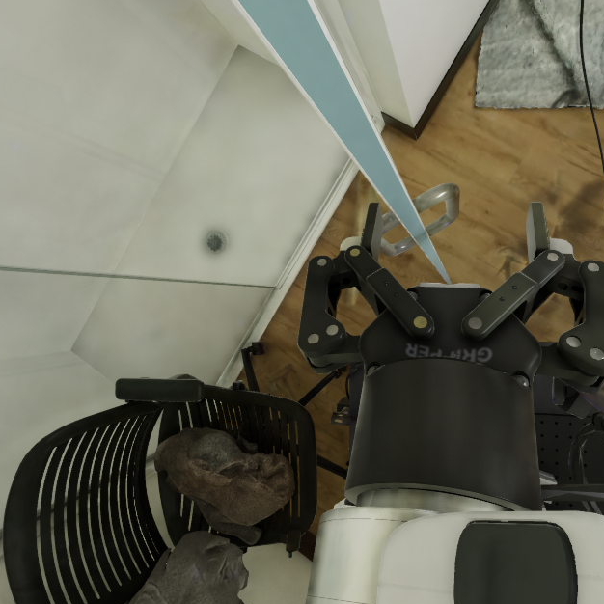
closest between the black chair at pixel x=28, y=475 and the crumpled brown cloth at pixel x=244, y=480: The black chair.
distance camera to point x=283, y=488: 47.6 in.
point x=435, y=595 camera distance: 4.1 in.
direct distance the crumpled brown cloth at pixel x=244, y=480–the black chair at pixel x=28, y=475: 18.1 in.
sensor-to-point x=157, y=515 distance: 59.6 in.
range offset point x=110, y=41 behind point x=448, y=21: 10.1 in.
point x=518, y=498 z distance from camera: 5.2 in.
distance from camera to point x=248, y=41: 68.1 in.
